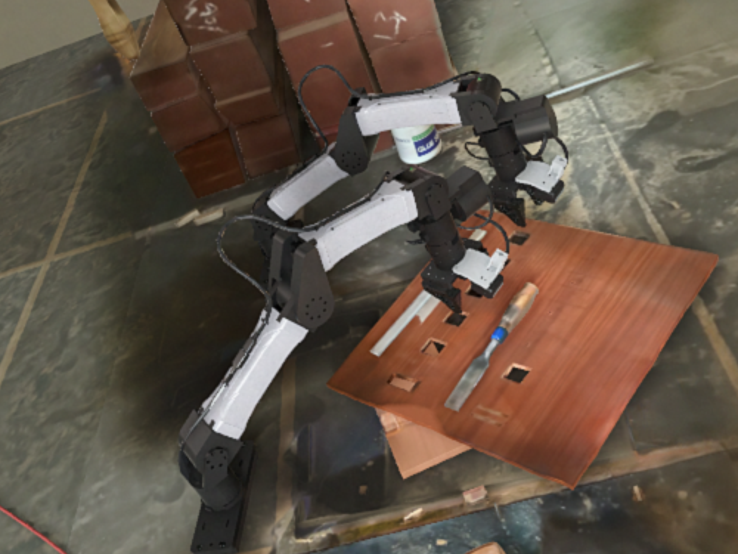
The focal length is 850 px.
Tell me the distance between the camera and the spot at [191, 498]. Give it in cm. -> 138
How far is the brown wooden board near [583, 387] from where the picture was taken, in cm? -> 125
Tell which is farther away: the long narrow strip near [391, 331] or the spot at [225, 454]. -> long narrow strip near [391, 331]
